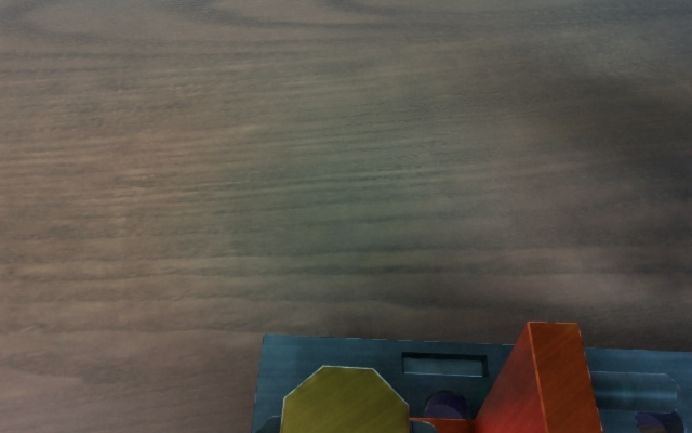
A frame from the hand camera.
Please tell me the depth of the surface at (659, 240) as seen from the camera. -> Roughly 11.0 inches from the viewpoint.
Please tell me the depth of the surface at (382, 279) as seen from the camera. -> Roughly 10.3 inches from the viewpoint.
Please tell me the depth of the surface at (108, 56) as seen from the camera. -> Roughly 13.8 inches from the viewpoint.
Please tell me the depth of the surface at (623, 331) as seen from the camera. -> Roughly 9.8 inches from the viewpoint.
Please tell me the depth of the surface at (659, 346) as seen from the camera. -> Roughly 9.7 inches from the viewpoint.
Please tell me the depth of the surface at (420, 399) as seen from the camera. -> Roughly 5.5 inches from the viewpoint.
